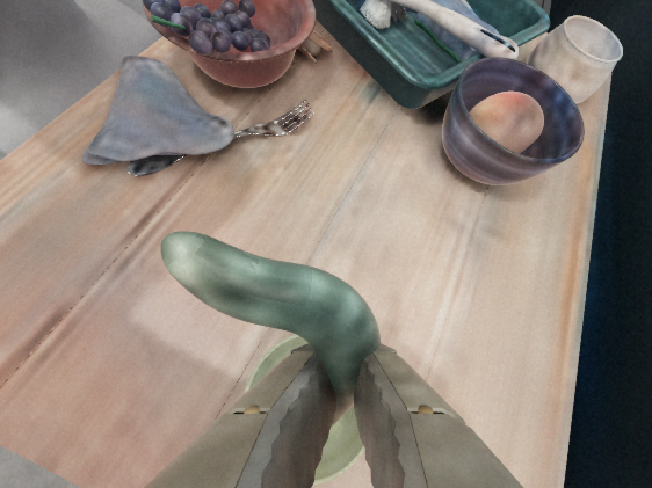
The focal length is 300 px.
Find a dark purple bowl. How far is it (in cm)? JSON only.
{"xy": [476, 84], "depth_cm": 34.5}
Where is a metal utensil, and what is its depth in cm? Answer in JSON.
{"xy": [263, 129], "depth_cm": 33.2}
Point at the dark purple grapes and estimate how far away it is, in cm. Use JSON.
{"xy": [217, 26], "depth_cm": 27.7}
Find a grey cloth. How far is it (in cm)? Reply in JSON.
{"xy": [151, 90], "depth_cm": 31.5}
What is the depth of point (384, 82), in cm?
37.9
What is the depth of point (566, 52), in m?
0.41
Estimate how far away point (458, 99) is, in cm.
29.1
